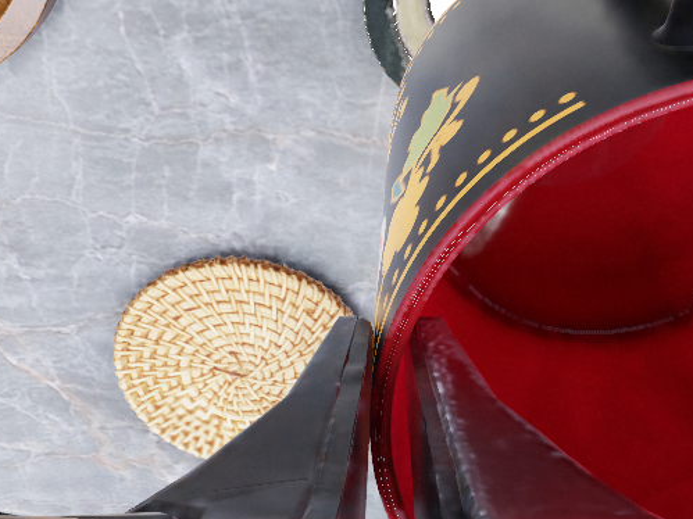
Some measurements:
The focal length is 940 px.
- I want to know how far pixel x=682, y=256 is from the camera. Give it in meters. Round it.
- 0.23 meters.
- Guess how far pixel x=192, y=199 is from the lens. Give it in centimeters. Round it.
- 34 centimeters.
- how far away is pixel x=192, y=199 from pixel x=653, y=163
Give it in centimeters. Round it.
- 17 centimeters.
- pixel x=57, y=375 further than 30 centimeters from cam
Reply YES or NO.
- YES.
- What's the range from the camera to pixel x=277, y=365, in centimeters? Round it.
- 36 centimeters.
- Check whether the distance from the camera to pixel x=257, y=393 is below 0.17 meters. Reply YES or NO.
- NO.
